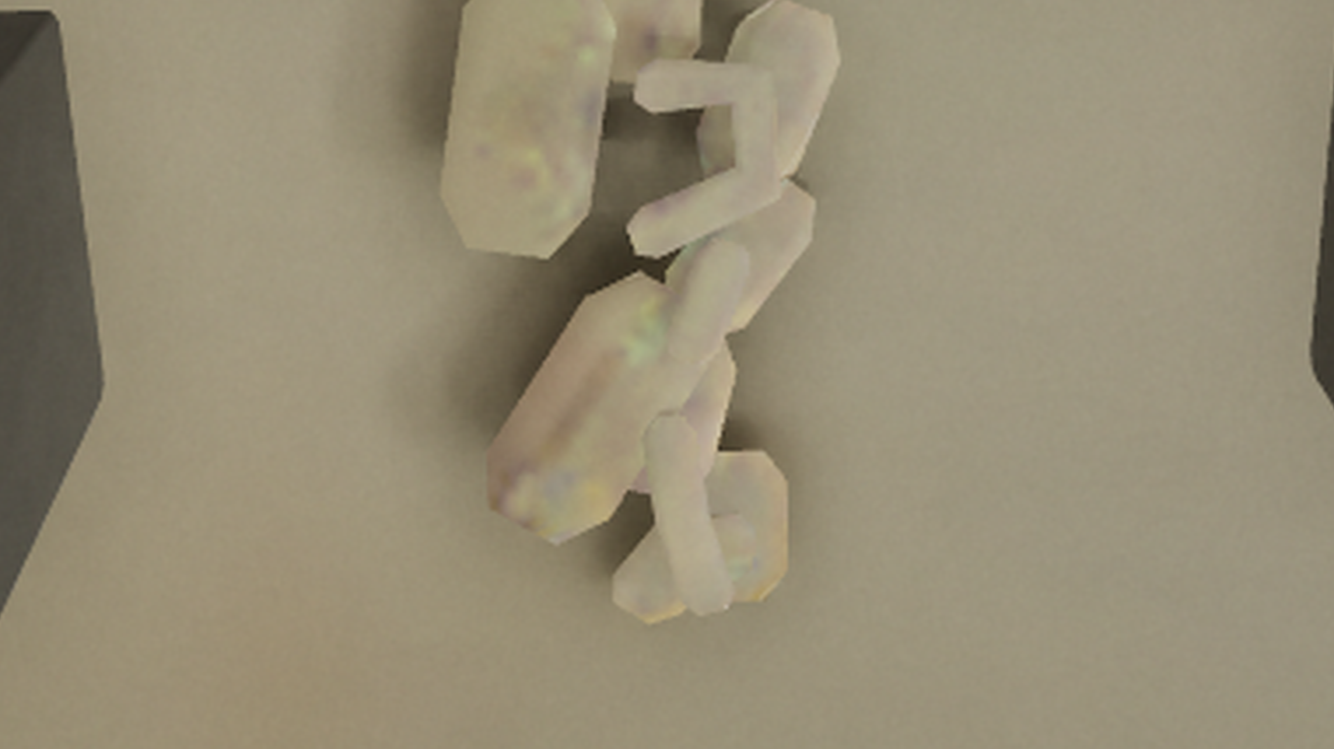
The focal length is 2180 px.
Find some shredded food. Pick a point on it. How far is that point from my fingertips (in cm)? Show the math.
Where the fingertips would meet: pixel (698, 190), depth ≈ 8.9 cm
Shredded food: pixel (512, 120), depth ≈ 12.5 cm
Ahead = object depth − fingertip depth = 12.5 − 8.9 = 3.6 cm
Right of the fingertips ≈ -0.9 cm
Down from the fingertips ≈ -0.2 cm
Distance = √(ahead² + right² + down²) = √(3.6² + (-0.9)² + (-0.2)²) = 3.7 cm
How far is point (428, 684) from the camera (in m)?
0.145
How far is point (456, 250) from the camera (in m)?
0.135
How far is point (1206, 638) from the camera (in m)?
0.144
